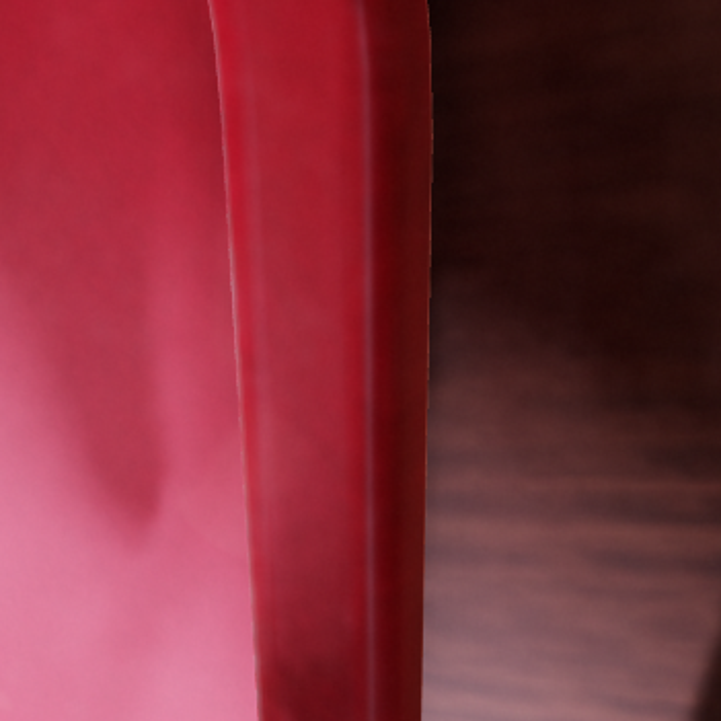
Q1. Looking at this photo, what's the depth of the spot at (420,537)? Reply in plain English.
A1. The estimated depth of the spot at (420,537) from the camera is 3 in.

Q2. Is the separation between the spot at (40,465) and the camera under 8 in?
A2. yes

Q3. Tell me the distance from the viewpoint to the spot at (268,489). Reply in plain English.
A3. From the viewpoint of this photo, the spot at (268,489) is 3 in away.

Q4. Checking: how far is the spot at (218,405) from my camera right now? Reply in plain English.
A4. The z-distance from the camera to the spot at (218,405) is 4 in.

